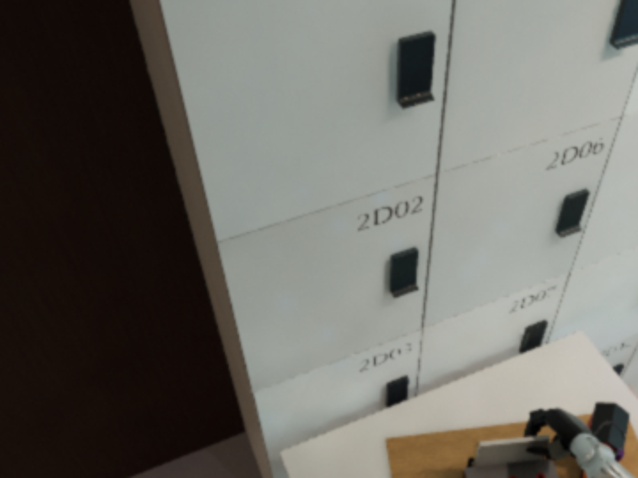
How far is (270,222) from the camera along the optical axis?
1.053 meters

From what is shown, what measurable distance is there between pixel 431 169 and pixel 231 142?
0.356m

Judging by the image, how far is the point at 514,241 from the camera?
134.9cm

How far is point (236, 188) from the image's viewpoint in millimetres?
982

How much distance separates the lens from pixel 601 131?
47.77 inches

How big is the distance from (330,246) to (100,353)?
3.071ft

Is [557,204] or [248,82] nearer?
[248,82]

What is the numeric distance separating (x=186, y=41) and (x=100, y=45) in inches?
20.78

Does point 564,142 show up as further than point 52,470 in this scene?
No

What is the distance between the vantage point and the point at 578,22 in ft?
3.309

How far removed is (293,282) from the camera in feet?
3.847

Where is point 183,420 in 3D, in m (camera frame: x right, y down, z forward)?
(-0.425, 0.571, 2.174)

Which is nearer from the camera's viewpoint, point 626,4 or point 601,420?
point 626,4

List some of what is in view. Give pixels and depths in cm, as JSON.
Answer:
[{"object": "locker door", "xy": [516, 218], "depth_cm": 129.7}]

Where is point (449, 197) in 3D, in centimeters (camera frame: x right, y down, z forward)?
(22.8, -7.3, 117.6)

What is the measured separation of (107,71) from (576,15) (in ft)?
2.746

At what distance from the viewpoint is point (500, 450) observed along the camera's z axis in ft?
4.358

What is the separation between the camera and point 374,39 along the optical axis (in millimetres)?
895
